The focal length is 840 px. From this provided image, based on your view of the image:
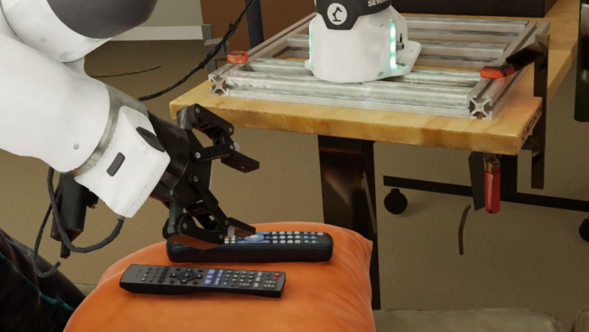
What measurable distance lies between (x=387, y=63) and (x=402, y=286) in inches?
41.12

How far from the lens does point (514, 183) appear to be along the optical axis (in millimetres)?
2448

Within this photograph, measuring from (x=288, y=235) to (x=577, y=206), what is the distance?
5.035 ft

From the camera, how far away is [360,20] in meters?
1.32

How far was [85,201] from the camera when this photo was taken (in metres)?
0.81

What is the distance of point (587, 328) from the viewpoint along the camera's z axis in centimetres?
123.0

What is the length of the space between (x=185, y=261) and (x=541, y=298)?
4.482ft

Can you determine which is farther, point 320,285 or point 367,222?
point 367,222

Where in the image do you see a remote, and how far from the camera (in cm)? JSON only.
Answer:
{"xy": [206, 279], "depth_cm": 98.3}

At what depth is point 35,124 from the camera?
0.68 meters

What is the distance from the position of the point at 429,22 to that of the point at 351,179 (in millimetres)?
442

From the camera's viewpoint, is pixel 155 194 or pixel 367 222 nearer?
pixel 155 194

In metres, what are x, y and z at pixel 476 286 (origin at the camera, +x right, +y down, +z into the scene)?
(0.484, 0.319, 2.241)

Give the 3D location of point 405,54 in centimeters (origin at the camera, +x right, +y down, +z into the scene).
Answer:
(18.9, -19.0, 143.5)

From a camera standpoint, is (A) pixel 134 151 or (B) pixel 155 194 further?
(B) pixel 155 194

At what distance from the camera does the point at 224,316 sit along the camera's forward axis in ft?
3.08

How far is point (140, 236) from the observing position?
2664mm

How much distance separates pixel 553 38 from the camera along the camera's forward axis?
159.8 centimetres
